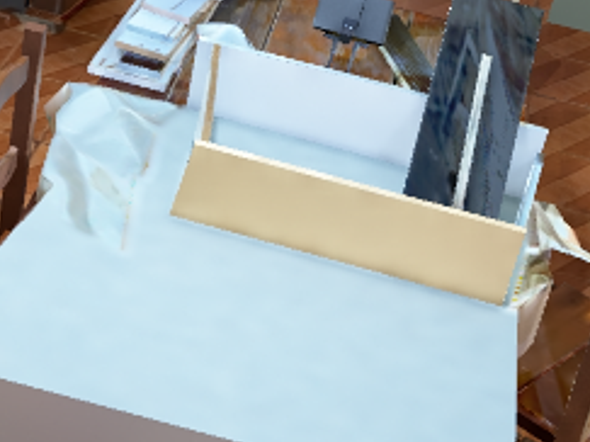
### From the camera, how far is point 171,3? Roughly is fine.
approx. 3.2 meters

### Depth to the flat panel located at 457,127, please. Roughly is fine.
approx. 2.9 meters

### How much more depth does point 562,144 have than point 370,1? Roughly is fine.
approx. 1.8 meters

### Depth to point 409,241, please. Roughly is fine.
approx. 2.7 meters

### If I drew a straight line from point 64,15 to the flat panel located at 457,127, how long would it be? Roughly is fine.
approx. 2.4 meters

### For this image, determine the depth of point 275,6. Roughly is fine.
approx. 3.5 meters

